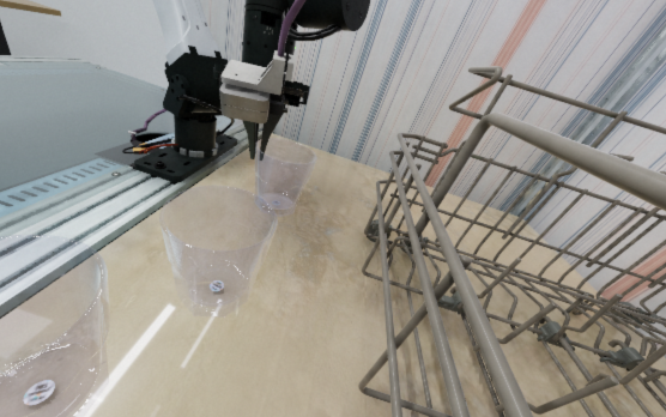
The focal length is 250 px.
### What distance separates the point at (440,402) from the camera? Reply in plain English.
Looks like 214 millimetres.

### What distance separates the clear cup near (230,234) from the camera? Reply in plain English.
Looks like 234 millimetres.

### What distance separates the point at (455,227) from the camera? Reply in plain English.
Looks like 508 millimetres.

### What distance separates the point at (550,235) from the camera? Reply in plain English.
Looks like 632 millimetres.

